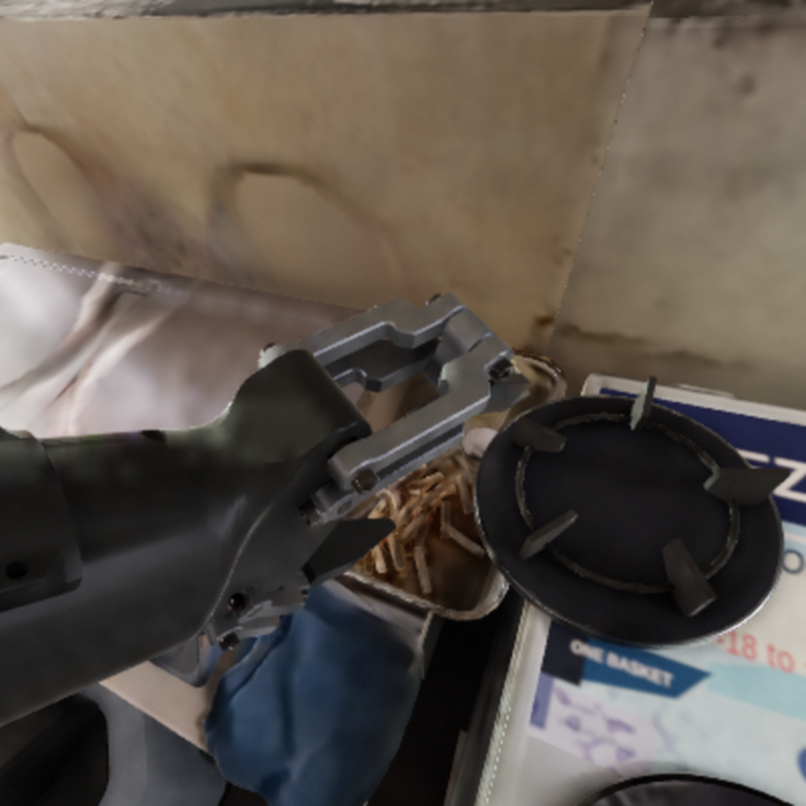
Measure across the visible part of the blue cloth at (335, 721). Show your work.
Physical size ≈ 14.2 cm
Endpoints: (247, 656), (390, 761)
Size in pixels = √((390 - 247)² + (761 - 656)²) = 177 px
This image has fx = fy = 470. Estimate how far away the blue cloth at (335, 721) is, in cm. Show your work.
Distance from the camera = focal length × physical size / size in pixels = 470 × 14.2 / 177 = 37.7 cm
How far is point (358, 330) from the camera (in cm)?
11.4
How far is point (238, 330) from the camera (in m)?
0.513
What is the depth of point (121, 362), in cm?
51.3
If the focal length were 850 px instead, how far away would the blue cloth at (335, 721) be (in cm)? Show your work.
Distance from the camera = focal length × physical size / size in pixels = 850 × 14.2 / 177 = 68.2 cm
